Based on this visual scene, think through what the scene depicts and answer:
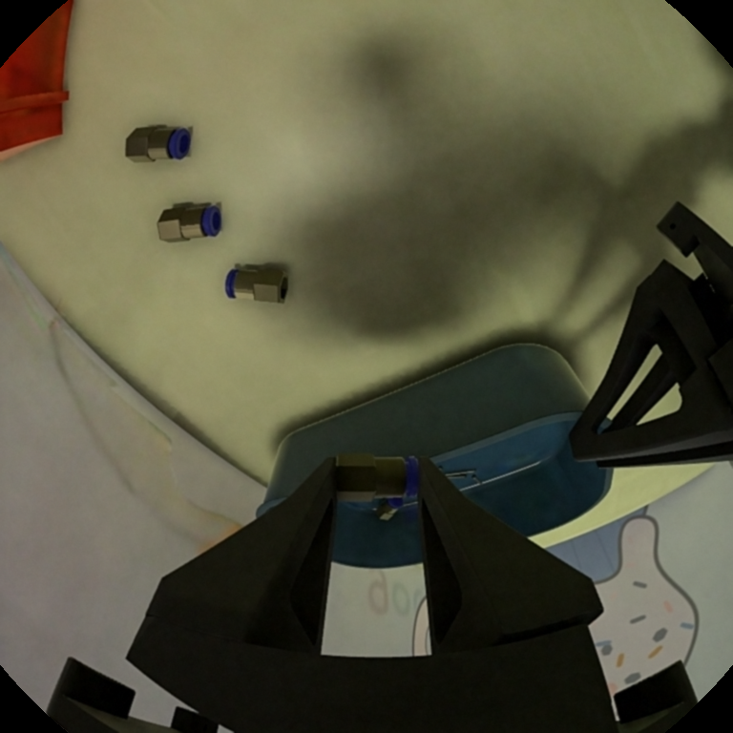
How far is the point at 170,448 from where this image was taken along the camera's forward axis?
0.209m

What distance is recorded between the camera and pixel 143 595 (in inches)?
5.26

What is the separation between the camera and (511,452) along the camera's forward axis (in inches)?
9.65

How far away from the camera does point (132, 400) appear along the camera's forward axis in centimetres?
20.4

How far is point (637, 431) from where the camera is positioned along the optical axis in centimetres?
8.9

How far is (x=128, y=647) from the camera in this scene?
0.335 feet

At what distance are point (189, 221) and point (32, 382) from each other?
0.160 meters

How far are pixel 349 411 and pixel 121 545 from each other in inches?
6.97

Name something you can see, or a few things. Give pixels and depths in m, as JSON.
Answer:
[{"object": "pipe connector", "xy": [389, 473], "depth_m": 0.108}]

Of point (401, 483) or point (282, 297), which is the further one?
point (282, 297)

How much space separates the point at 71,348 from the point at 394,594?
0.478 m

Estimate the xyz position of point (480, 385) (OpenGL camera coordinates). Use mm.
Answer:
(60, -10, -164)

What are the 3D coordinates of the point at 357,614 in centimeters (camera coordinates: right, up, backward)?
(-1.0, -28.0, -29.5)

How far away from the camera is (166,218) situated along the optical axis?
12.2 cm

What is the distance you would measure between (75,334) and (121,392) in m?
0.064

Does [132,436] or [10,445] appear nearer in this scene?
[10,445]

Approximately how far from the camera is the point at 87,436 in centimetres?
15.5
